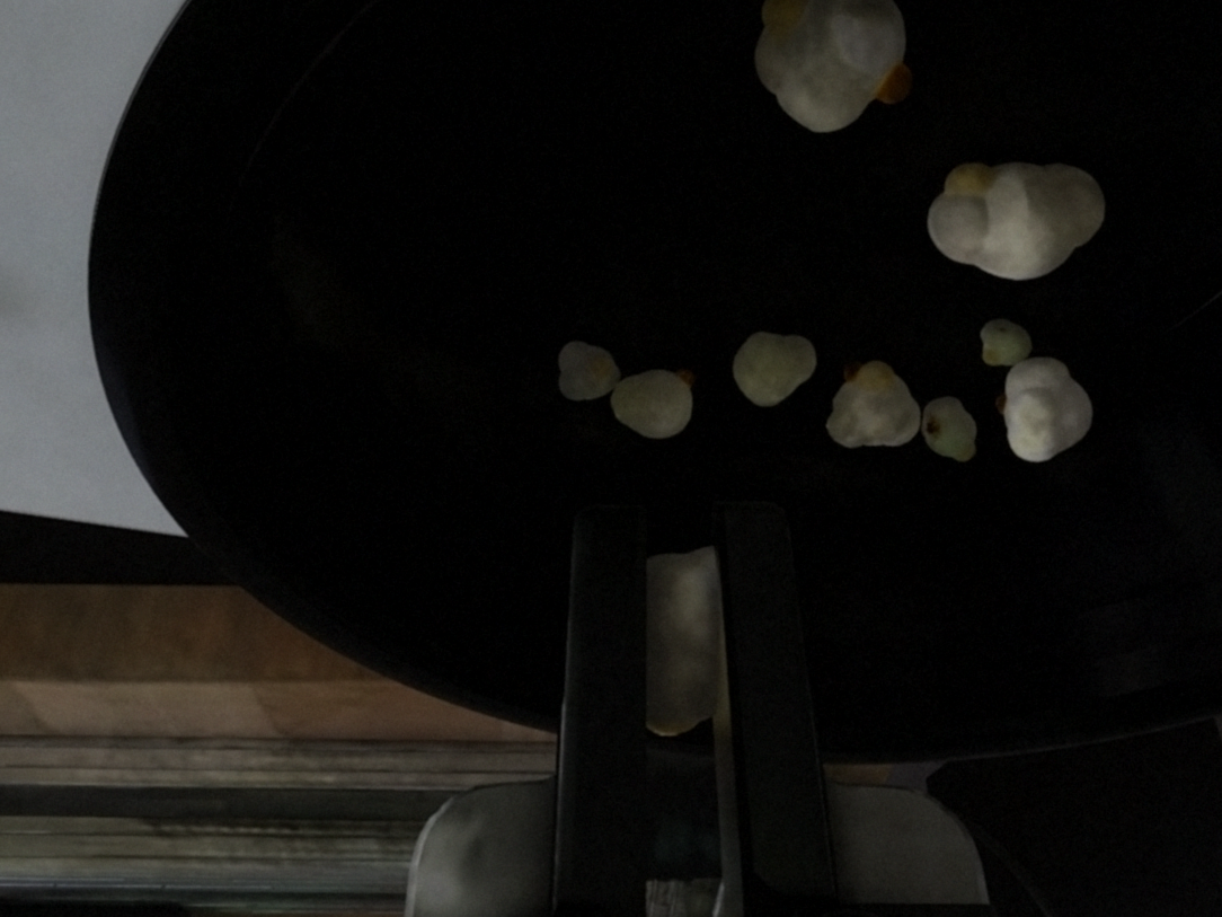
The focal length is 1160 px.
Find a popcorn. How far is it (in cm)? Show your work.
Location: (961, 430)
Endpoints: (948, 397), (948, 456)
Size in the image = 456 - 397 = 59 px
True size: about 1.0 cm
Distance = focal length * true size / size in the image = 1160 * 1.0 / 59 = 19.7 cm
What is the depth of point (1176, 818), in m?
0.936
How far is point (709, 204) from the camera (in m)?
0.170
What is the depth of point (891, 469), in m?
0.209
